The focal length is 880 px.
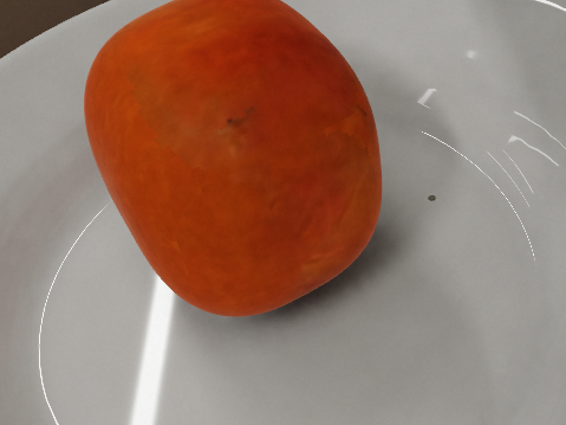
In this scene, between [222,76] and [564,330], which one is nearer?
[222,76]

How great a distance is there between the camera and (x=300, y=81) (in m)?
0.177

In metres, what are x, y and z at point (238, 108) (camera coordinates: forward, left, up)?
(0.173, 0.009, 0.020)

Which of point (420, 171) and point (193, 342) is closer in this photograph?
point (193, 342)

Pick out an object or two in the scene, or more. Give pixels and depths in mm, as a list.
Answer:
- orange fruit [218,111]: 173 mm

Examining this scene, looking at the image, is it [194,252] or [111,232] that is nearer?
[194,252]

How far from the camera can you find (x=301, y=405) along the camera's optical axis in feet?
0.664

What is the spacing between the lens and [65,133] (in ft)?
0.858

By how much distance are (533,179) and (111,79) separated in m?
0.112

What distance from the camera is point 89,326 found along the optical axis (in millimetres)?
229

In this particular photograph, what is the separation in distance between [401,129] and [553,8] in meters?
0.054

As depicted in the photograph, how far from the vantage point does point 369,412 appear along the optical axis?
0.650 feet

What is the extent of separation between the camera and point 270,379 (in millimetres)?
209

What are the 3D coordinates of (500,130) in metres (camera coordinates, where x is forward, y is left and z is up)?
(0.240, -0.060, 0.022)

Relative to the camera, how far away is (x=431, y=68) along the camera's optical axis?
0.838 feet

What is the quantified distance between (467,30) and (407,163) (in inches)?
1.71

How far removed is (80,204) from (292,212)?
0.320 feet

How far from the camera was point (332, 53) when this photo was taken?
0.610ft
